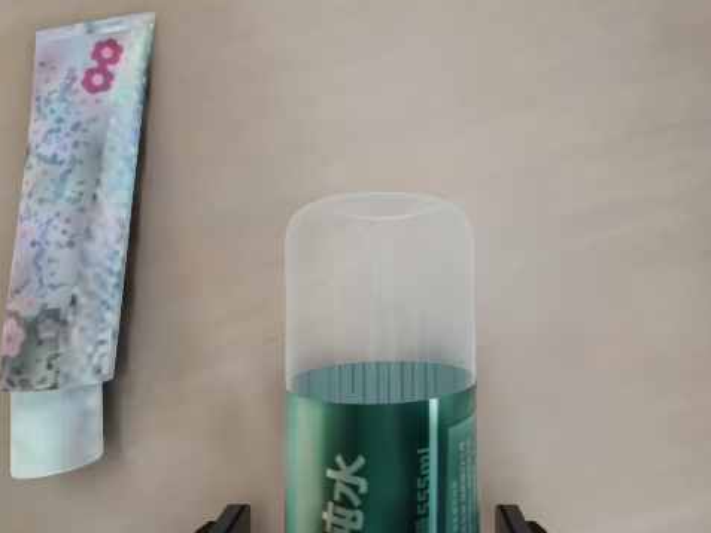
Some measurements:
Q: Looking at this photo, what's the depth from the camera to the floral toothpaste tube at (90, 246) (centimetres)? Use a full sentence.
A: Measured from the camera, the floral toothpaste tube at (90, 246) is 16.7 centimetres away.
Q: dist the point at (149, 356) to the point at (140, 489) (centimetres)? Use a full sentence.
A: The distance separating the point at (149, 356) and the point at (140, 489) is roughly 5.4 centimetres.
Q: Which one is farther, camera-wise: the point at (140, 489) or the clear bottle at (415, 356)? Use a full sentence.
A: Looking at the point at (140, 489) and the clear bottle at (415, 356), the one further back is the point at (140, 489).
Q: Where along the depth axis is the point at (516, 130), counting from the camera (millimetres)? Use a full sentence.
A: In camera coordinates, the point at (516, 130) has a depth of 177 millimetres.
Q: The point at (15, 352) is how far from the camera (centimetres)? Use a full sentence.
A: In camera coordinates, the point at (15, 352) has a depth of 15.7 centimetres.
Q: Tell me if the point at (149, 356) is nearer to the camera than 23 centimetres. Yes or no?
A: yes
